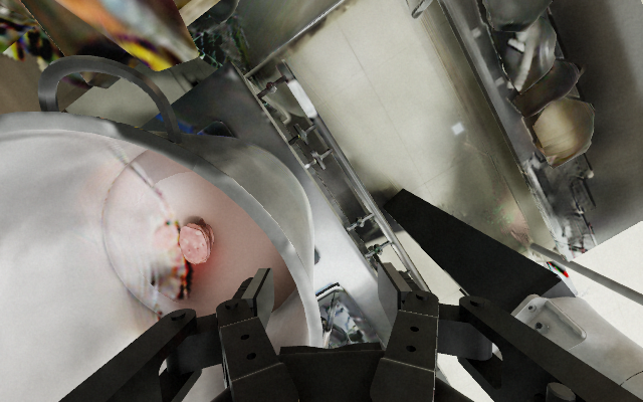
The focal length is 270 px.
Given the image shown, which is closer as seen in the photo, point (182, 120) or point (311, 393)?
point (311, 393)

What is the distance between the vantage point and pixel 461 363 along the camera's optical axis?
0.333ft

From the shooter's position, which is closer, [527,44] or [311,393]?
[311,393]

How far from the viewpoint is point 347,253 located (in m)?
0.55

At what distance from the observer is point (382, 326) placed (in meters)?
0.59

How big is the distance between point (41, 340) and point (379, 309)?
534 mm

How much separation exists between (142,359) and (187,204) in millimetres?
371

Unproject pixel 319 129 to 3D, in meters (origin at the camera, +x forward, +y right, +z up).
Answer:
(0.538, -0.003, 0.145)

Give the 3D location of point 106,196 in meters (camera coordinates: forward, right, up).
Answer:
(0.410, -0.329, 0.007)

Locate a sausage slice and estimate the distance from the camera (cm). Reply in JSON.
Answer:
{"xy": [190, 246], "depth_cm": 39.9}

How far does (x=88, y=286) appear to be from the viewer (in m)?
0.39

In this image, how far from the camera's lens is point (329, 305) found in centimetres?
75.4

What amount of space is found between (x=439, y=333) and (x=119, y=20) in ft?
1.04

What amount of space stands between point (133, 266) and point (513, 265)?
0.73m

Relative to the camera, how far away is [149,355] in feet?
0.26

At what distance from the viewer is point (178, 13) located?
24.2 centimetres

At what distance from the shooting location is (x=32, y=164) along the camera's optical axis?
255 mm

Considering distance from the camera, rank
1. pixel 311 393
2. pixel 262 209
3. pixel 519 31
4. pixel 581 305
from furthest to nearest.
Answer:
1. pixel 519 31
2. pixel 581 305
3. pixel 262 209
4. pixel 311 393
